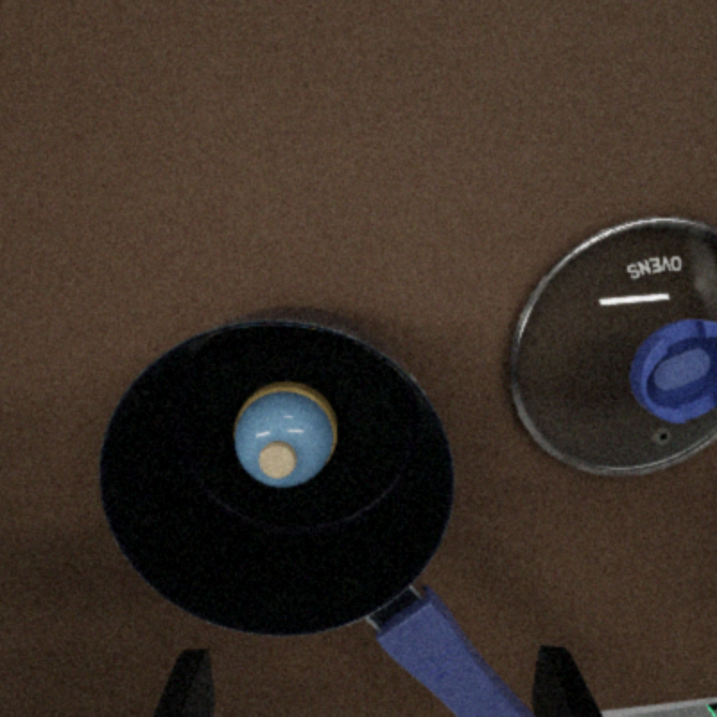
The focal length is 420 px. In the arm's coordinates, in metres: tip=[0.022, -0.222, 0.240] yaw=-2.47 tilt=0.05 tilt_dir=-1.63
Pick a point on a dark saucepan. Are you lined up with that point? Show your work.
Dark saucepan: pixel (246, 563)
Going straight down, the gripper lands at: (356, 411)
Error right in the picture ≈ -0.071 m
Error up in the picture ≈ -0.086 m
Picture right, in the arm's axes = (cos(yaw), sin(yaw)) = (cos(-2.47), sin(-2.47)) = (-0.783, -0.622)
Picture up, in the arm's axes = (-sin(yaw), cos(yaw)) = (0.622, -0.783)
Move = error right × picture right + error up × picture up = -0.071 × (-0.783, -0.622) + (-0.086) × (0.622, -0.783) = (0.002, 0.111) m
Goal = tip + move = (0.022, -0.222) + (0.002, 0.111) = (0.024, -0.111) m
Length of the move = √(0.002² + 0.111²) = 0.111 m
Lined up (within 0.02 m)? 0.111 ≥ 0.02, so no
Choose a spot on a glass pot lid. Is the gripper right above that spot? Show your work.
Glass pot lid: pixel (612, 357)
Going straight down, the gripper lands at: (356, 411)
Error right in the picture ≈ 0.152 m
Error up in the picture ≈ 0.042 m
Picture right, in the arm's axes = (cos(yaw), sin(yaw)) = (cos(-2.47), sin(-2.47)) = (-0.783, -0.622)
Picture up, in the arm's axes = (-sin(yaw), cos(yaw)) = (0.622, -0.783)
Move = error right × picture right + error up × picture up = 0.152 × (-0.783, -0.622) + 0.042 × (0.622, -0.783) = (-0.093, -0.127) m
Goal = tip + move = (0.022, -0.222) + (-0.093, -0.127) = (-0.071, -0.349) m
Length of the move = √((-0.093)² + (-0.127)²) = 0.157 m
Lined up (within 0.02 m)? 0.157 ≥ 0.02, so no
